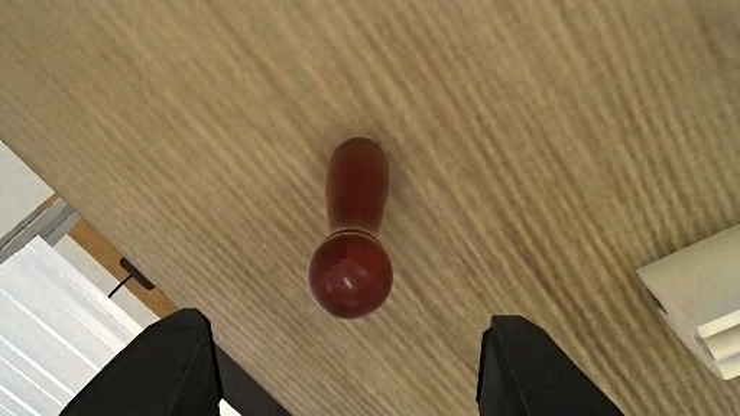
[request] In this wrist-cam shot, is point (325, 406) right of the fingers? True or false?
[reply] false
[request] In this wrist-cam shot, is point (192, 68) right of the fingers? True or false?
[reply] false
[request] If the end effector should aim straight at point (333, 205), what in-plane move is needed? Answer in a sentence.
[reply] The move is 0.005 m left and 0.016 m up.
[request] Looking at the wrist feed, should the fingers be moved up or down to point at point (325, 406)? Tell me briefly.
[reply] Down, as the camera sees it.
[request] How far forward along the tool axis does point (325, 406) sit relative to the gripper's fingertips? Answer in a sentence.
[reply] Point (325, 406) is 0.076 m ahead.
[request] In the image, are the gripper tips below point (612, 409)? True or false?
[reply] False.
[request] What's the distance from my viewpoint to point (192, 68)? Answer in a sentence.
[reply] It's about 0.167 m away.
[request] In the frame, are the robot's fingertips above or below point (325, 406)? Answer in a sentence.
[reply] In the frame, the robot's fingertips are above point (325, 406).
